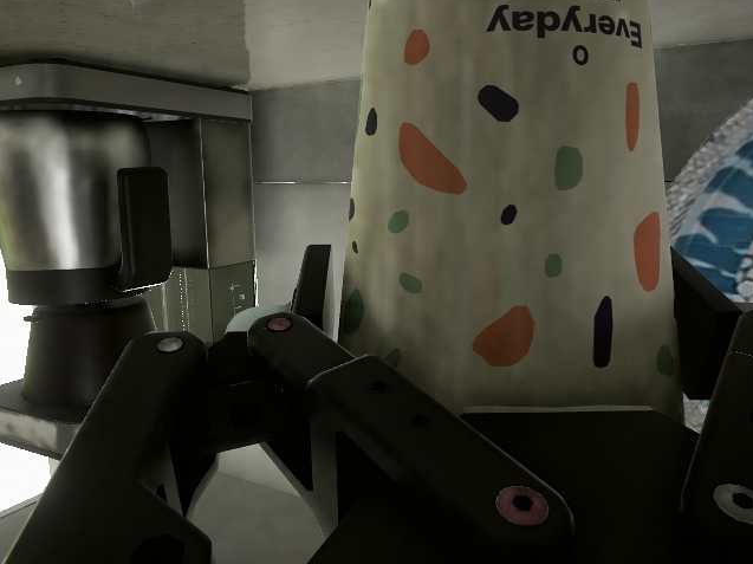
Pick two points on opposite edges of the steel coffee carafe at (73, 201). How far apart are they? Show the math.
Actual span ≈ 17.1 cm
Edges: (69, 110), (79, 303)
Apparent span = √((79 - 69)² + (303 - 110)²) = 193 px
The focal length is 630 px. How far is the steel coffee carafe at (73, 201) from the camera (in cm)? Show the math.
Distance = focal length · actual span / apparent span = 630 · 17.1 / 193 = 55.8 cm
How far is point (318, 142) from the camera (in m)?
0.680
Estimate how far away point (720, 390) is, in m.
0.090
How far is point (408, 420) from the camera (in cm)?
8.3
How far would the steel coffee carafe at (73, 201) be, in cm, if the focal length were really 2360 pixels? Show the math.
Distance = focal length · actual span / apparent span = 2360 · 17.1 / 193 = 209.1 cm
